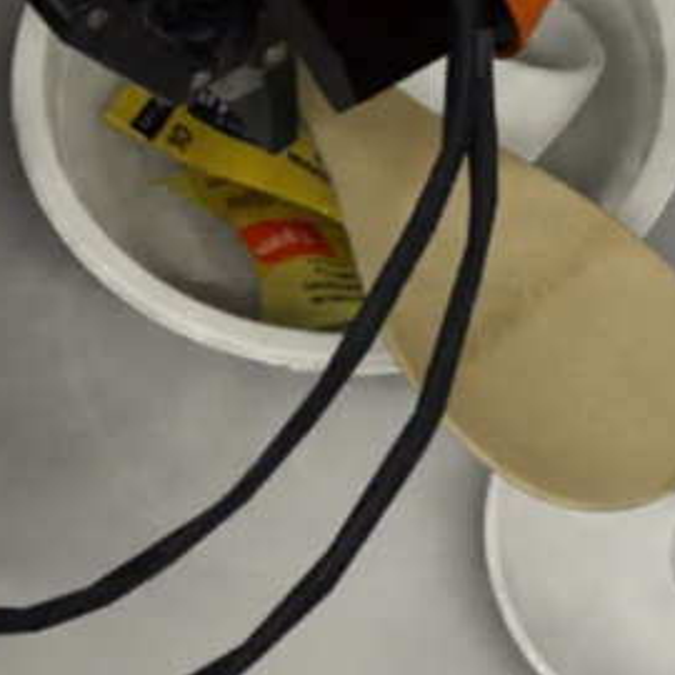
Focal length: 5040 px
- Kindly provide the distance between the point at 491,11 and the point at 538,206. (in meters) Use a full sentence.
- From the point at 491,11 to the point at 538,206 it is 0.172 metres.
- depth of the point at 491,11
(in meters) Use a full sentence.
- The picture puts the point at 491,11 at a depth of 0.882 metres.
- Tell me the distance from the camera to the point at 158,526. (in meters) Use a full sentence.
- Along the camera's viewing axis, the point at 158,526 is 1.148 metres out.
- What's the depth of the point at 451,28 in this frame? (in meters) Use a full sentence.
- Measured from the camera, the point at 451,28 is 0.878 metres away.
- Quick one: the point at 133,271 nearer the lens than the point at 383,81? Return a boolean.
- false
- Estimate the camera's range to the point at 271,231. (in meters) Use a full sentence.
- Seen from the camera, the point at 271,231 lies at a depth of 1.173 metres.
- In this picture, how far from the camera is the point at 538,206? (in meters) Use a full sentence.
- The range from the camera to the point at 538,206 is 1.051 metres.
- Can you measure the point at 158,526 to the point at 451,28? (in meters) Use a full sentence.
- The point at 451,28 lies at a distance from the point at 158,526 of about 0.293 metres.
